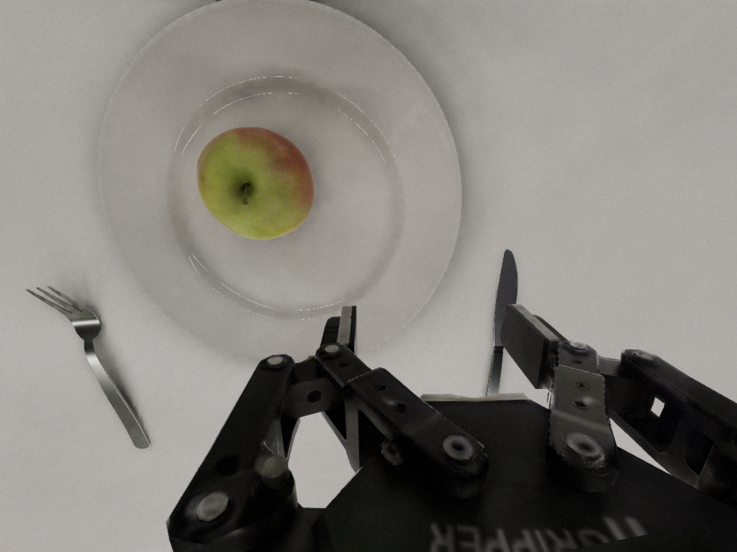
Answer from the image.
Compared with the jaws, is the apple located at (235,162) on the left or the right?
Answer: left
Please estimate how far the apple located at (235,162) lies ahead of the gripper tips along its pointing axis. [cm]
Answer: ~3.3 cm
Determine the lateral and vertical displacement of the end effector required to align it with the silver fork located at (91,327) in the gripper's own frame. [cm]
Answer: left by 27.6 cm, down by 6.3 cm
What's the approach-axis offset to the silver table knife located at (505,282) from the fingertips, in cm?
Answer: ~10.5 cm
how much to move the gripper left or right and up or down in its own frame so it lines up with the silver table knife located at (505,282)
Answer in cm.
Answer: right by 8.7 cm, down by 2.1 cm
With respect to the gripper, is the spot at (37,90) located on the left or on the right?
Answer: left
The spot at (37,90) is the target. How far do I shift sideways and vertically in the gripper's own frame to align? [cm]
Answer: left by 26.8 cm, up by 12.4 cm
